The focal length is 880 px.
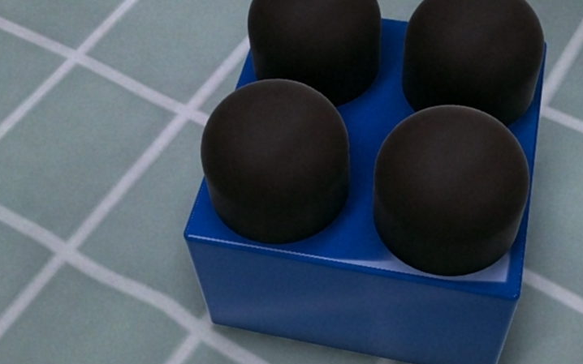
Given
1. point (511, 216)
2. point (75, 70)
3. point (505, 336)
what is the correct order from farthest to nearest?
1. point (75, 70)
2. point (505, 336)
3. point (511, 216)

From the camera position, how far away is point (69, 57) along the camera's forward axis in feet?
0.785

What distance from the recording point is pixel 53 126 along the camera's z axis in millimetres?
226

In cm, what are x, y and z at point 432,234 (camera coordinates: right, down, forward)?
(2.3, 0.9, 14.3)

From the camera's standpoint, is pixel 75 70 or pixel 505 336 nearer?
pixel 505 336

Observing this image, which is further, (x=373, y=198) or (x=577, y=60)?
(x=577, y=60)

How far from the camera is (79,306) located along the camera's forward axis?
0.197 m

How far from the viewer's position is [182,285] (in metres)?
0.199

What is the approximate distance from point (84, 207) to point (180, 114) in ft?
0.113

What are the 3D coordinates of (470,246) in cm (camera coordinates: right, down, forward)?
(3.0, 1.1, 14.5)

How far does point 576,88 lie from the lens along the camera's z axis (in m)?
0.223

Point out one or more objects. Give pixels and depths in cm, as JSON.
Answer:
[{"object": "toy block", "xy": [427, 211], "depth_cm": 14.1}]

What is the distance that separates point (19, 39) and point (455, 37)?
0.138 m

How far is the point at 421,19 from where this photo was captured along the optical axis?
6.41 inches

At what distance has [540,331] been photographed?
18.8cm

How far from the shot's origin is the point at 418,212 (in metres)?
0.142

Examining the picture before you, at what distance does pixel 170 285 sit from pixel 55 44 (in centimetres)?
8.4

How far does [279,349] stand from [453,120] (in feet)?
0.229
